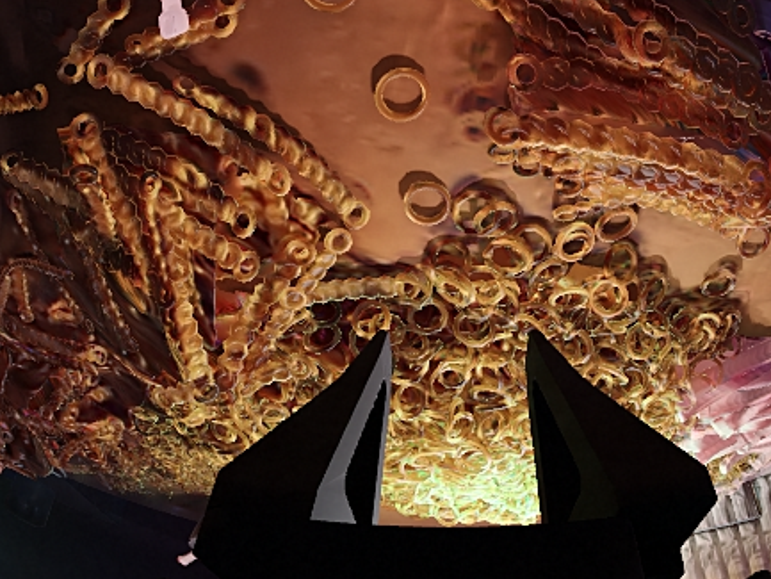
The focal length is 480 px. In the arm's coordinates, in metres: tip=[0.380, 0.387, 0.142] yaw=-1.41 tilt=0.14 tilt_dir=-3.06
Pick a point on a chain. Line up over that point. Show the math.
Chain: at (97, 152)
Spot straight below the gripper: (458, 132)
Gap right in the picture ≈ -0.203 m
Gap up in the picture ≈ 0.018 m (as if seen from straight overhead; perspective puts the point's pixel below the landing spot)
Picture right, in the arm's axes = (cos(yaw), sin(yaw)) = (cos(-1.41), sin(-1.41)) = (0.160, -0.987)
Picture up, in the arm's axes = (-sin(yaw), cos(yaw)) = (0.987, 0.160)
Move = gap right × picture right + gap up × picture up = -0.203 × (0.160, -0.987) + 0.018 × (0.987, 0.160) = (-0.015, 0.203) m
New position = tip + move = (0.380, 0.387) + (-0.015, 0.203) = (0.365, 0.590) m
Distance to move = √((-0.015)² + 0.203²) = 0.204 m
Already lined up (within 0.02 m)? 0.204 ≥ 0.02, so no
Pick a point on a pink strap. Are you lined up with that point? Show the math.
Pink strap: at (173, 15)
Spot straight below the gripper: (458, 132)
Gap right in the picture ≈ -0.128 m
Gap up in the picture ≈ 0.083 m
Picture right, in the arm's axes = (cos(yaw), sin(yaw)) = (cos(-1.41), sin(-1.41)) = (0.160, -0.987)
Picture up, in the arm's axes = (-sin(yaw), cos(yaw)) = (0.987, 0.160)
Move = gap right × picture right + gap up × picture up = -0.128 × (0.160, -0.987) + 0.083 × (0.987, 0.160) = (0.061, 0.140) m
New position = tip + move = (0.380, 0.387) + (0.061, 0.140) = (0.441, 0.527) m
Distance to move = √(0.061² + 0.140²) = 0.153 m
Lined up (within 0.02 m)? 0.153 ≥ 0.02, so no
